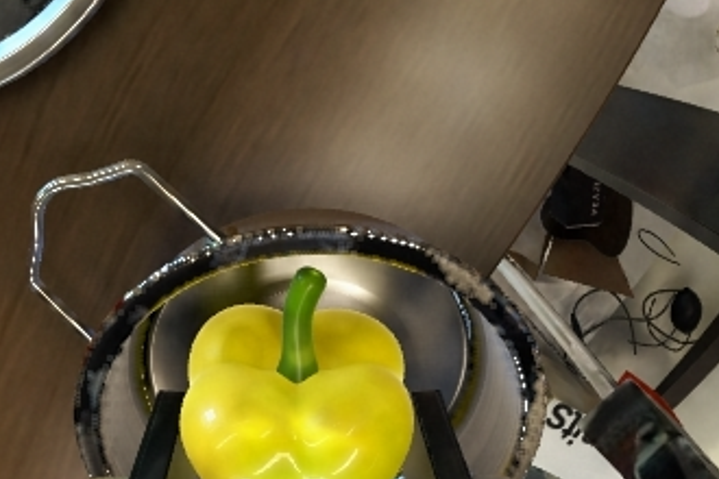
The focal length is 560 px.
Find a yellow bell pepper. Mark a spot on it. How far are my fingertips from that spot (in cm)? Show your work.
Where the fingertips would meet: at (298, 415), depth ≈ 12.8 cm
Yellow bell pepper: at (319, 449), depth ≈ 8.9 cm
Ahead = object depth − fingertip depth = 8.9 − 12.8 = -3.9 cm
Right of the fingertips ≈ 0.3 cm
Down from the fingertips ≈ -0.4 cm
Total distance = √(ahead² + right² + down²) = √((-3.9)² + 0.3² + (-0.4)²) = 3.9 cm
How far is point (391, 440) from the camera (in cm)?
9.1
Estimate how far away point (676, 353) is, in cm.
97.8
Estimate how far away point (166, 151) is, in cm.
11.3
